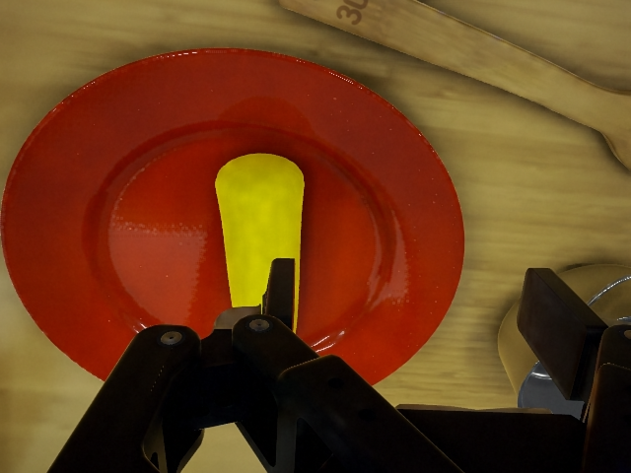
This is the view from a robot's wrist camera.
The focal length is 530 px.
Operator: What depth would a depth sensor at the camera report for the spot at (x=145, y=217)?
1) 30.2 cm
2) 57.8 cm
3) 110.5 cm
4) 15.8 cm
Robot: 1
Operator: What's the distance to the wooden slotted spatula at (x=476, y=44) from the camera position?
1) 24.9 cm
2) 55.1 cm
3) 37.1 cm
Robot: 1
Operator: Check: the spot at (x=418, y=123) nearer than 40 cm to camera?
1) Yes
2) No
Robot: 1
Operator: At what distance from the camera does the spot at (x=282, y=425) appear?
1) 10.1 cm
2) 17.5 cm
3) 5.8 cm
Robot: 1
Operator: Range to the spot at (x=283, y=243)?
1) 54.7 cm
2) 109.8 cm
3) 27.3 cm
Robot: 3
